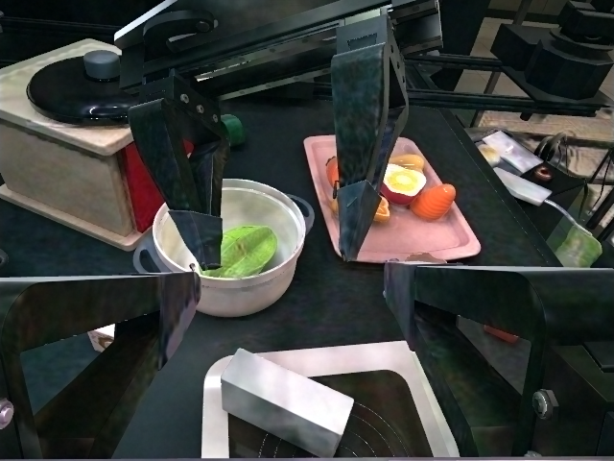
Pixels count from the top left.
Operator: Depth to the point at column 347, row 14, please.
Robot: 6.4 inches
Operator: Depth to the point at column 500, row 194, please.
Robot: 19.7 inches
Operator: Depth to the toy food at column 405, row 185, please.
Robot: 17.5 inches
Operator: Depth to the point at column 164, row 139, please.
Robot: 7.1 inches
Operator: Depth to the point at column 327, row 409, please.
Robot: 8.3 inches
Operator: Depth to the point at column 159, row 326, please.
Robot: 4.4 inches
